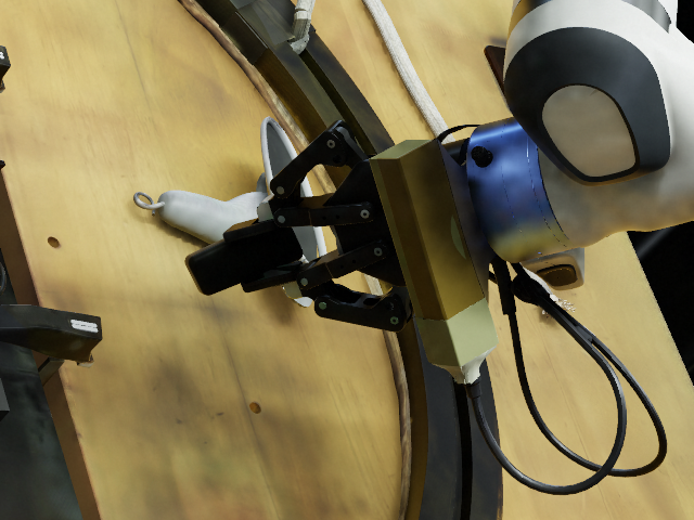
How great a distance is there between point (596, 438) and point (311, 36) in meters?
0.37

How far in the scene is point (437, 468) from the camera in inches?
69.80

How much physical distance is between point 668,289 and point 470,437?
0.58m

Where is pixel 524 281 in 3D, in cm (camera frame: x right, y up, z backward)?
(10.9, -1.3, -160.5)

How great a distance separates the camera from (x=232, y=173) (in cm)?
189.3

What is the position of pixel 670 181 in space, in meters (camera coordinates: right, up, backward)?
(0.186, 0.045, -1.511)

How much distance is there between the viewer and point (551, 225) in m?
1.55

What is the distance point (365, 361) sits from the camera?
1850mm

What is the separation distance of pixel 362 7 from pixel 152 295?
447mm

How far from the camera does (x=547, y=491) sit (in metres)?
1.56

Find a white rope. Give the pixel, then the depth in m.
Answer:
(415, 94), 2.072 m

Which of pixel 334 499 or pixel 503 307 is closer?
pixel 503 307

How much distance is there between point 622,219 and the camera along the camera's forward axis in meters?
1.54

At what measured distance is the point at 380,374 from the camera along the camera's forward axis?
185.0 cm

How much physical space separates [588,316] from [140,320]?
0.44 meters

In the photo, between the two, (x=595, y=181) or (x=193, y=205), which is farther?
(x=193, y=205)

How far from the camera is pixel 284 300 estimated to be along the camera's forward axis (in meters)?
1.84

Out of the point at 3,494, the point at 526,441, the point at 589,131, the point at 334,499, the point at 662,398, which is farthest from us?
the point at 662,398
